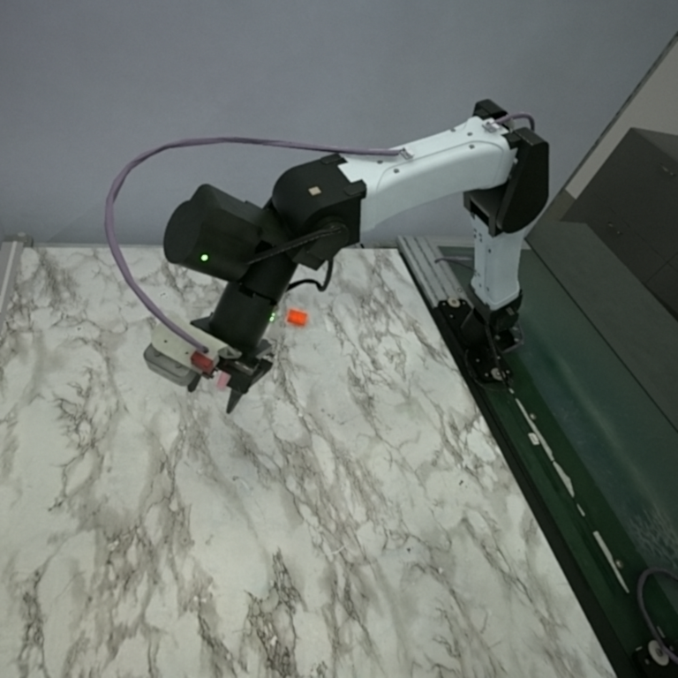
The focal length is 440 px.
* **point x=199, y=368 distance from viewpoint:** 36 cm.
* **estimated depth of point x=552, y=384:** 83 cm.
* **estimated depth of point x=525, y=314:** 94 cm.
